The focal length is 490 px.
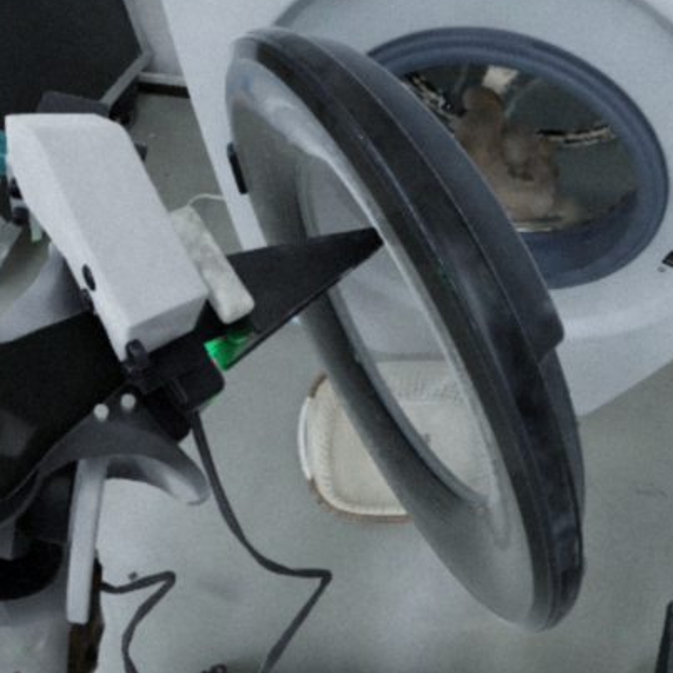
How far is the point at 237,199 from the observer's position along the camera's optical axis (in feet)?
1.851

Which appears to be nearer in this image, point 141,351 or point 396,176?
point 141,351

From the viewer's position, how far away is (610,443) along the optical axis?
2.582 ft

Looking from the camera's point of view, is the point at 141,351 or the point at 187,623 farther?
the point at 187,623

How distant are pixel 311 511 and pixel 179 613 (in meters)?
0.296

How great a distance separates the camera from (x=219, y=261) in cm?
9.8

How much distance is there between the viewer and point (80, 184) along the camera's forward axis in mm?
86

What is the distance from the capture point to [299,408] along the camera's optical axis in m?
0.848

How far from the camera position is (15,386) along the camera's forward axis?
8.1 centimetres

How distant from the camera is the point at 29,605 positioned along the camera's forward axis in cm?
9.1

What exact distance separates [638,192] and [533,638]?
27.89 inches

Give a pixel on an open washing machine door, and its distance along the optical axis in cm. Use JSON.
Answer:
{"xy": [463, 289], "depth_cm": 14.1}

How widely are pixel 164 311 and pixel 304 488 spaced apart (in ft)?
2.473

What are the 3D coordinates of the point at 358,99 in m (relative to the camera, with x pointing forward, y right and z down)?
(0.157, 0.007, -0.083)

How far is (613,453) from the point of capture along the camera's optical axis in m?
0.779

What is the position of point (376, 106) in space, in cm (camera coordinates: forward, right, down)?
(15.5, 1.3, -7.9)

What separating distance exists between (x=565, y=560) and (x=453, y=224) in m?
0.133

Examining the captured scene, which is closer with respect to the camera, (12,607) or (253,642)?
(12,607)
